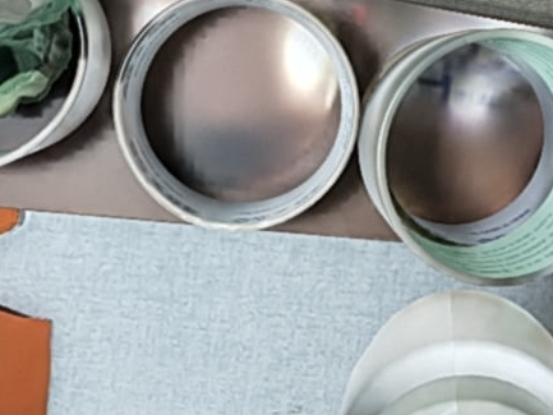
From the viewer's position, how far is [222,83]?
1.104 ft

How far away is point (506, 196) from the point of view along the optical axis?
1.137ft

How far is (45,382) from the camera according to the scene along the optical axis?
1.388ft

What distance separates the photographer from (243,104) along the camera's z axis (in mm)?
338

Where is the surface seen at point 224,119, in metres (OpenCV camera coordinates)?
(-0.019, -0.035, 0.339)

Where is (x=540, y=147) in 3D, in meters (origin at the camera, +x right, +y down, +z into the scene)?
(0.112, -0.025, 0.343)

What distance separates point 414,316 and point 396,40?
0.604ft

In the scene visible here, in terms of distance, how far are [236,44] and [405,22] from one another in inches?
2.67

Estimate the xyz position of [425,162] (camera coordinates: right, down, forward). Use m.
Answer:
(0.062, -0.018, 0.343)

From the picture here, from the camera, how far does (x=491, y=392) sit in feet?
0.446

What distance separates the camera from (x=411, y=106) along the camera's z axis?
13.36 inches

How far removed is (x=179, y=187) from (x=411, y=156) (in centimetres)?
9.3

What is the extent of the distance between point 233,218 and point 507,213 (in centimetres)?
11.3

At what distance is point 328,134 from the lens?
34.1 cm

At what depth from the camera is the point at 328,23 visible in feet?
1.093

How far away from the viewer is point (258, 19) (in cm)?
33.2
